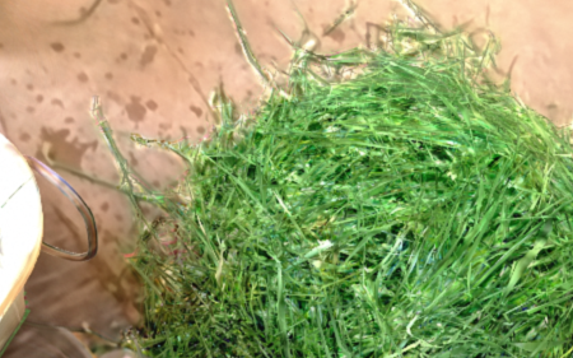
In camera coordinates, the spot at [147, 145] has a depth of 687 millimeters.
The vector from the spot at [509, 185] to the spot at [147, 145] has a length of 506 millimeters.
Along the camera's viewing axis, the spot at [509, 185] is 595 millimeters out.
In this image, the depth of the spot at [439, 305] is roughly 577 millimeters.
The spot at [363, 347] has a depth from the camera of 581 millimeters.
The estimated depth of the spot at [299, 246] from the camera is 616 millimeters.
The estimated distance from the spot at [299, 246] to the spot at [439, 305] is 185 millimeters.
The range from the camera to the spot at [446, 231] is 583 millimeters.
